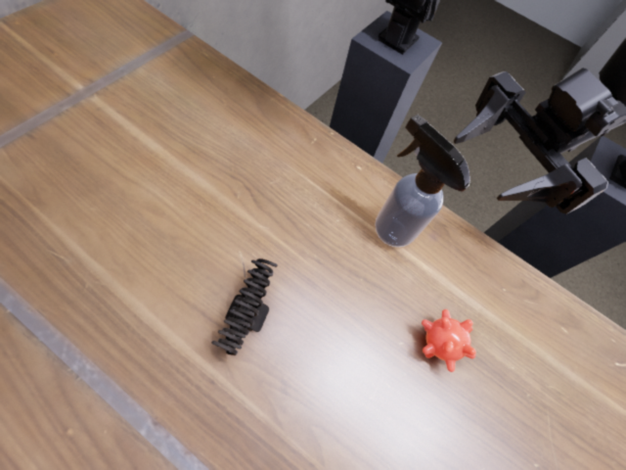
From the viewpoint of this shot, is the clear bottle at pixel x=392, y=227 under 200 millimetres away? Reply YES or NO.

NO.

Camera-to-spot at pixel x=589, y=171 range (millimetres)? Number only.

394

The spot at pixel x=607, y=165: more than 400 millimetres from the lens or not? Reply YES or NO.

YES.

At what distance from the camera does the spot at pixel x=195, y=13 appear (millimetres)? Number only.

928

